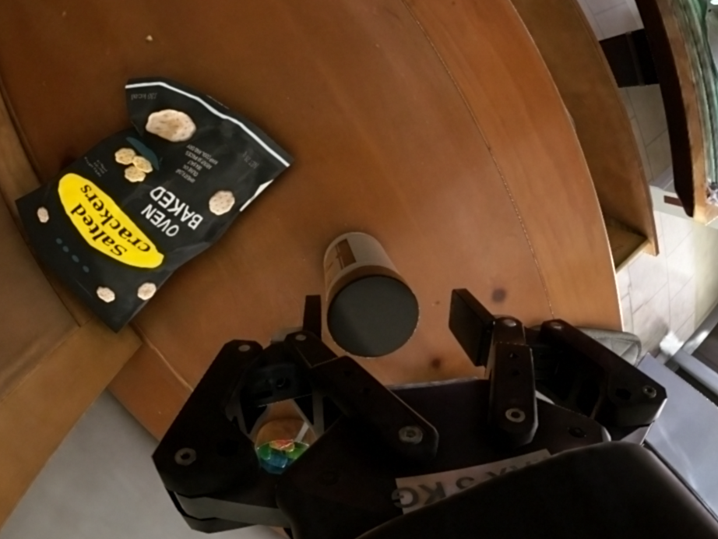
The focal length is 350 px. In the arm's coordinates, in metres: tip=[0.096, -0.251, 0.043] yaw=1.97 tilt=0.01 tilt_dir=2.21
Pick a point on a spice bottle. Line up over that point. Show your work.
Spice bottle: pixel (337, 262)
Going straight down, the gripper lands at: (384, 302)
Error right in the picture ≈ -0.022 m
Error up in the picture ≈ 0.012 m
Picture right, in the arm's axes = (cos(yaw), sin(yaw)) = (cos(1.97), sin(1.97)) = (-0.389, 0.921)
Picture up, in the arm's axes = (-sin(yaw), cos(yaw)) = (-0.921, -0.389)
Move = error right × picture right + error up × picture up = -0.022 × (-0.389, 0.921) + 0.012 × (-0.921, -0.389) = (-0.002, -0.025) m
Goal = tip + move = (0.096, -0.251) + (-0.002, -0.025) = (0.094, -0.276) m
Distance to move = √((-0.002)² + (-0.025)²) = 0.025 m
Lined up already (within 0.02 m)? 0.025 ≥ 0.02, so no
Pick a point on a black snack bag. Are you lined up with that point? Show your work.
Black snack bag: pixel (185, 203)
Going straight down, the gripper lands at: (384, 302)
Error right in the picture ≈ -0.111 m
Error up in the picture ≈ 0.047 m
Picture right, in the arm's axes = (cos(yaw), sin(yaw)) = (cos(1.97), sin(1.97)) = (-0.389, 0.921)
Picture up, in the arm's axes = (-sin(yaw), cos(yaw)) = (-0.921, -0.389)
Move = error right × picture right + error up × picture up = -0.111 × (-0.389, 0.921) + 0.047 × (-0.921, -0.389) = (0.000, -0.121) m
Goal = tip + move = (0.096, -0.251) + (0.000, -0.121) = (0.096, -0.372) m
Distance to move = √(0.000² + (-0.121)²) = 0.121 m
Lined up (within 0.02 m)? 0.121 ≥ 0.02, so no
